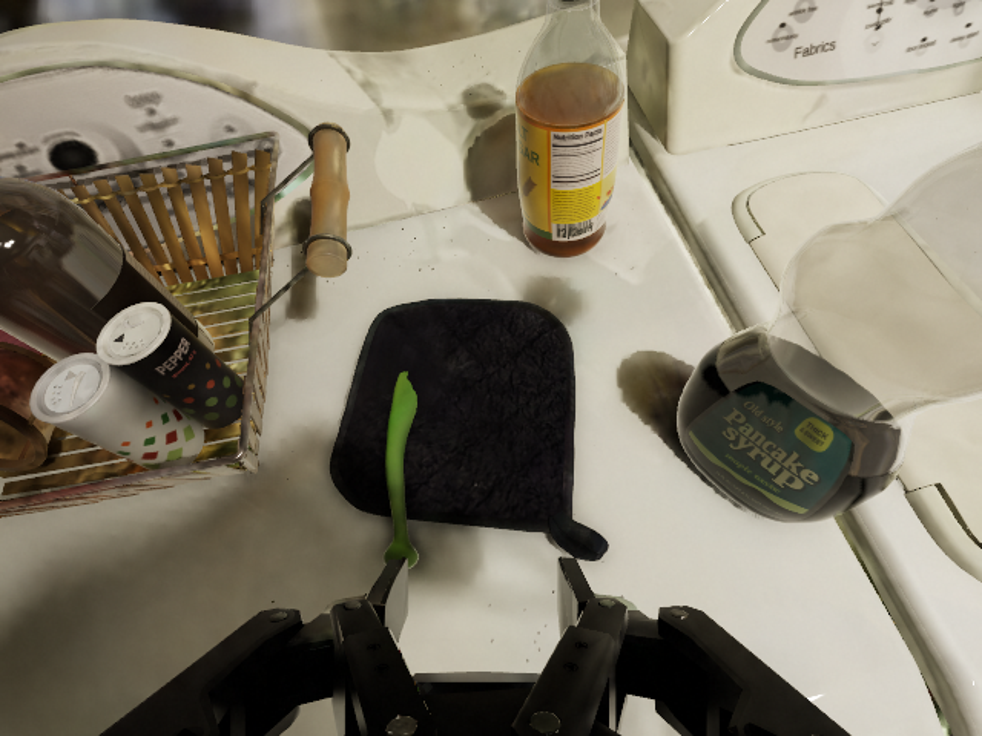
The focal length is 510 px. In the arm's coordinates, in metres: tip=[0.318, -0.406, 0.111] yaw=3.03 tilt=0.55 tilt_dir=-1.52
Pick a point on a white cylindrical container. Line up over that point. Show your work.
White cylindrical container: at (129, 423)
Going straight down, the gripper lands at: (505, 608)
Offset right in the picture ~ -0.206 m
Offset up in the picture ~ 0.090 m
Picture right, in the arm's axes = (cos(yaw), sin(yaw)) = (cos(3.03), sin(3.03)) = (-0.994, 0.111)
Picture up, in the arm's axes = (-sin(yaw), cos(yaw)) = (-0.111, -0.994)
Move = offset right * picture right + offset up * picture up = -0.206 * (-0.994, 0.111) + 0.090 * (-0.111, -0.994) = (0.195, -0.112) m
Target = tip + move = (0.318, -0.406) + (0.195, -0.112) = (0.513, -0.518) m
Distance to move = sqrt(0.195**2 + (-0.112)**2) = 0.225 m
Lined up already (within 0.02 m)? 0.225 >= 0.02, so no
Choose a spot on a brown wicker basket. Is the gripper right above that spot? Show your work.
Brown wicker basket: at (326, 252)
Going straight down, the gripper lands at: (505, 608)
Offset right in the picture ~ -0.070 m
Offset up in the picture ~ 0.137 m
Picture right, in the arm's axes = (cos(yaw), sin(yaw)) = (cos(3.03), sin(3.03)) = (-0.994, 0.111)
Picture up, in the arm's axes = (-sin(yaw), cos(yaw)) = (-0.111, -0.994)
Move = offset right * picture right + offset up * picture up = -0.070 * (-0.994, 0.111) + 0.137 * (-0.111, -0.994) = (0.054, -0.144) m
Target = tip + move = (0.318, -0.406) + (0.054, -0.144) = (0.372, -0.550) m
Distance to move = sqrt(0.054**2 + (-0.144)**2) = 0.154 m
Lined up (within 0.02 m)? 0.154 >= 0.02, so no
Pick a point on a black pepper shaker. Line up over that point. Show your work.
Black pepper shaker: at (158, 351)
Going straight down, the gripper lands at: (505, 608)
Offset right in the picture ~ -0.182 m
Offset up in the picture ~ 0.121 m
Picture right, in the arm's axes = (cos(yaw), sin(yaw)) = (cos(3.03), sin(3.03)) = (-0.994, 0.111)
Picture up, in the arm's axes = (-sin(yaw), cos(yaw)) = (-0.111, -0.994)
Move = offset right * picture right + offset up * picture up = -0.182 * (-0.994, 0.111) + 0.121 * (-0.111, -0.994) = (0.167, -0.140) m
Target = tip + move = (0.318, -0.406) + (0.167, -0.140) = (0.485, -0.546) m
Distance to move = sqrt(0.167**2 + (-0.140)**2) = 0.218 m
Lined up already (within 0.02 m)? 0.218 >= 0.02, so no
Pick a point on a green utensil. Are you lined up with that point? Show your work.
Green utensil: at (404, 394)
Going straight down, the gripper lands at: (505, 608)
Offset right in the picture ~ -0.064 m
Offset up in the picture ~ 0.128 m
Picture right, in the arm's axes = (cos(yaw), sin(yaw)) = (cos(3.03), sin(3.03)) = (-0.994, 0.111)
Picture up, in the arm's axes = (-sin(yaw), cos(yaw)) = (-0.111, -0.994)
Move = offset right * picture right + offset up * picture up = -0.064 * (-0.994, 0.111) + 0.128 * (-0.111, -0.994) = (0.049, -0.134) m
Target = tip + move = (0.318, -0.406) + (0.049, -0.134) = (0.367, -0.540) m
Distance to move = sqrt(0.049**2 + (-0.134)**2) = 0.143 m
Lined up (within 0.02 m)? 0.143 >= 0.02, so no
